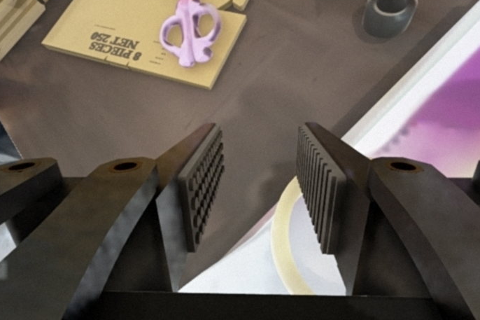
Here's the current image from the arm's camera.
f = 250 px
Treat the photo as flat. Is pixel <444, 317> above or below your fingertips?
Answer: below
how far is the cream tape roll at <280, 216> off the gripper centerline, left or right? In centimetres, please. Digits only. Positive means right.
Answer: 1.2
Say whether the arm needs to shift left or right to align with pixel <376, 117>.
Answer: right
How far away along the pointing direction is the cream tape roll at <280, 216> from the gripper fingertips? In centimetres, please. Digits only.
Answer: 1.2
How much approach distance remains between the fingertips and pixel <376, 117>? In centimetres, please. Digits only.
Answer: 9.0
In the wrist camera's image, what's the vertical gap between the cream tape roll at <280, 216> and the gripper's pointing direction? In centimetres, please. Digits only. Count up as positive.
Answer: -4.0
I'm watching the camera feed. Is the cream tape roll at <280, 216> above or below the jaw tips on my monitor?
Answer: below
